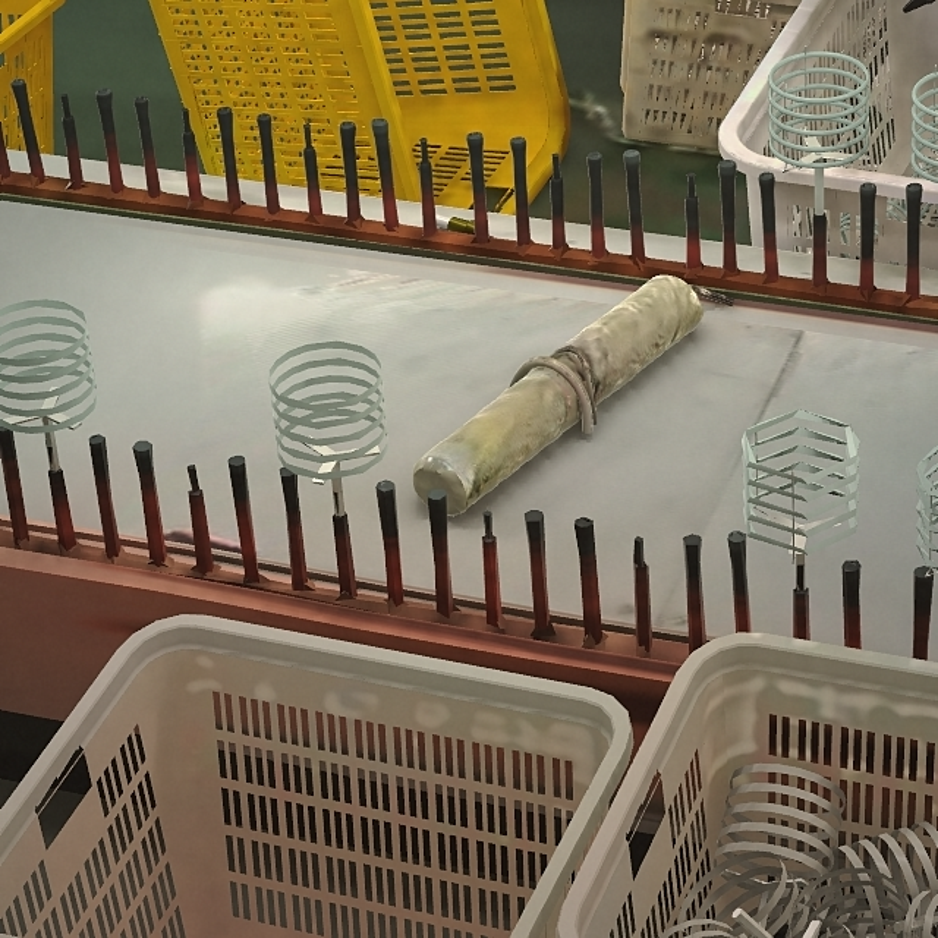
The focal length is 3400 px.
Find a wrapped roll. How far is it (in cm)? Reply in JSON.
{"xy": [550, 394], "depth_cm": 361.4}
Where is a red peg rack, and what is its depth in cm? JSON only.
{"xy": [132, 198], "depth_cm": 410.4}
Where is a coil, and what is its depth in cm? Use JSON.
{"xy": [929, 142], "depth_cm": 363.3}
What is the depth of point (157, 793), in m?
3.31
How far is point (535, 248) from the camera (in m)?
3.94
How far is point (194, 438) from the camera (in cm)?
370.1
